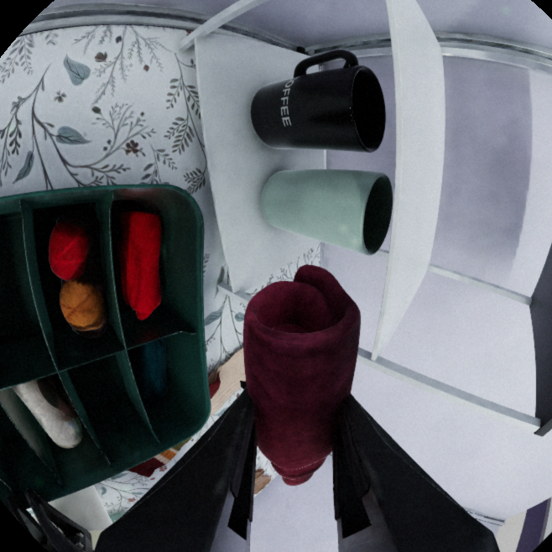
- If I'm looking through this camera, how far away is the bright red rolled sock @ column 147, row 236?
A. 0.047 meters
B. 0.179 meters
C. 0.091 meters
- B
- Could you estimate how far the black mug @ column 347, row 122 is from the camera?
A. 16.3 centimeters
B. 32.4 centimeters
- A
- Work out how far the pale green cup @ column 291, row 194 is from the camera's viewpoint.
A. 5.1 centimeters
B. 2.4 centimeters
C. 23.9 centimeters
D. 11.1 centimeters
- C
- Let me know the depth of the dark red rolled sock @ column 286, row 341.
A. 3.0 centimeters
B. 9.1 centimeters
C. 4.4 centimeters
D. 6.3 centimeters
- D
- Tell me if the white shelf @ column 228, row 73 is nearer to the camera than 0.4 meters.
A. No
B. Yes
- B
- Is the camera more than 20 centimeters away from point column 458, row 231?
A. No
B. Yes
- B
